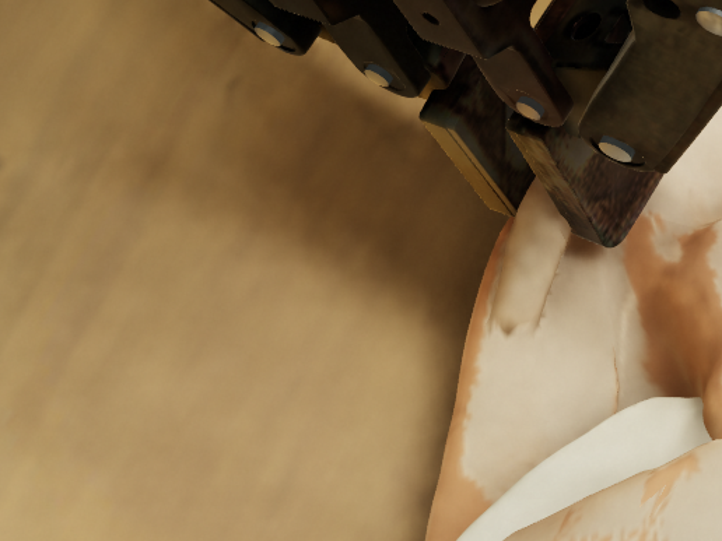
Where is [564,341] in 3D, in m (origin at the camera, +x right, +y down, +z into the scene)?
(0.033, 0.012, 0.306)

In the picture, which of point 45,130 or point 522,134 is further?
point 45,130

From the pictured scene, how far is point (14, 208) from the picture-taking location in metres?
0.338

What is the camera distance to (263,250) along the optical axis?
0.339m

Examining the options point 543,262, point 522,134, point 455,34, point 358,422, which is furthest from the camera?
point 358,422

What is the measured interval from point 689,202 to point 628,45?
8.7cm

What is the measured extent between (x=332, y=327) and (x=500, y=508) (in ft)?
0.223

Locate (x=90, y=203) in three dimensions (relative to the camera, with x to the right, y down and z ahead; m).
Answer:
(-0.049, -0.012, 0.339)

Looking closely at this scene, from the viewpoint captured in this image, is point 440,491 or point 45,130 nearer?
point 440,491

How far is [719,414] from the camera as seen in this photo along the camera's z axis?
286mm

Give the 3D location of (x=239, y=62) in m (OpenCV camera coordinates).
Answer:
(-0.023, -0.039, 0.348)

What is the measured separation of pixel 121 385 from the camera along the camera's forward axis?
0.331m

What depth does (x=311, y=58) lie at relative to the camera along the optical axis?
13.74 inches

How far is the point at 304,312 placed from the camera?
33.7cm

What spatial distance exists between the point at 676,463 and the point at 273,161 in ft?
0.378

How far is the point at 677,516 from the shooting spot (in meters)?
0.253

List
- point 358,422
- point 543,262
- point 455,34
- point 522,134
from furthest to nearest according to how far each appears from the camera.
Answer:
point 358,422
point 543,262
point 522,134
point 455,34

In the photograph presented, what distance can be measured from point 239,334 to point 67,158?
0.045 m

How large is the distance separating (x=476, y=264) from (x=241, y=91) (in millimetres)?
54

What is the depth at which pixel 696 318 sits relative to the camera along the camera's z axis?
0.298 metres

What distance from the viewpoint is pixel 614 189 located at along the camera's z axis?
29.5 cm

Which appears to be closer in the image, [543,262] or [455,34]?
[455,34]

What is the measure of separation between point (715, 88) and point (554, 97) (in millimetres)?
43
